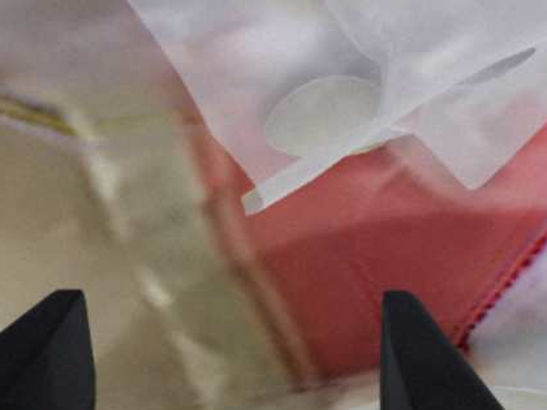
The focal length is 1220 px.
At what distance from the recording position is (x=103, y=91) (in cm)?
20.0

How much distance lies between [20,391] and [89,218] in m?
0.113

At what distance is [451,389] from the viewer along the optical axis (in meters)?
0.096

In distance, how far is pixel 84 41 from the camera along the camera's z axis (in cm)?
19.6

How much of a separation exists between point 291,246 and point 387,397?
106 millimetres

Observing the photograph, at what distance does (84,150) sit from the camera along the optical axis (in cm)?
20.6

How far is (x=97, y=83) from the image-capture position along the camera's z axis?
0.200m

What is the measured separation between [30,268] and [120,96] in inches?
1.49

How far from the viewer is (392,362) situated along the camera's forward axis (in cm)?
10.6

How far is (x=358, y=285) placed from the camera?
0.736 ft

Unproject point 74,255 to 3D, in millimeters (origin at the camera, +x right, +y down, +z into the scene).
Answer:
(-35, 9, 217)

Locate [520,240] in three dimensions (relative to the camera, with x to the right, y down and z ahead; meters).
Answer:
(0.045, 0.006, 0.221)

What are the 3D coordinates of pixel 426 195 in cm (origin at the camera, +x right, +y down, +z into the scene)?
(2.7, -0.2, 21.5)

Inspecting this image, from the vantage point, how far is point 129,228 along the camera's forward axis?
214 mm

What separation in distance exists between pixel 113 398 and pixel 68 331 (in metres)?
0.120

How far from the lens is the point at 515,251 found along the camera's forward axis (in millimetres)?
222
